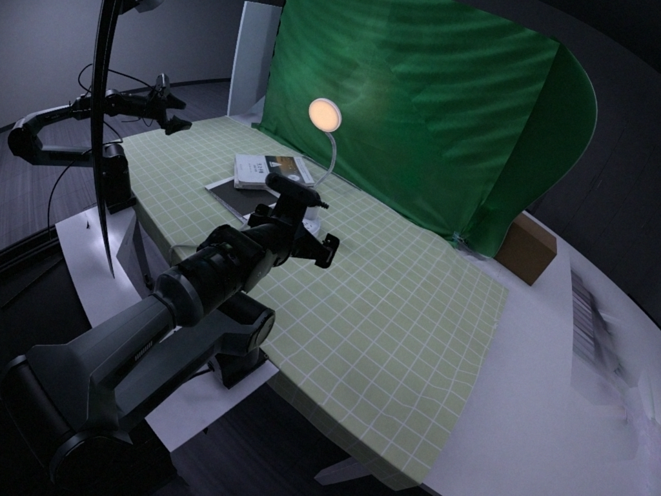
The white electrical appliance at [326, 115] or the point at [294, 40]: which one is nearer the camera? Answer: The white electrical appliance at [326, 115].
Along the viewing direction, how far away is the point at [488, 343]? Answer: 25.4 inches.
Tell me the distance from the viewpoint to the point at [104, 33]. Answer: 10.1 inches.
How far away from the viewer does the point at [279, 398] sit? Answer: 44.5 inches.
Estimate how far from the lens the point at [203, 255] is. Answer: 10.3 inches.
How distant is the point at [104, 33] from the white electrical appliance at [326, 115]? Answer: 18.7 inches.
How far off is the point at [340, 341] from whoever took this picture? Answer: 22.2 inches.
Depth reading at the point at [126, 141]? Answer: 37.7 inches.
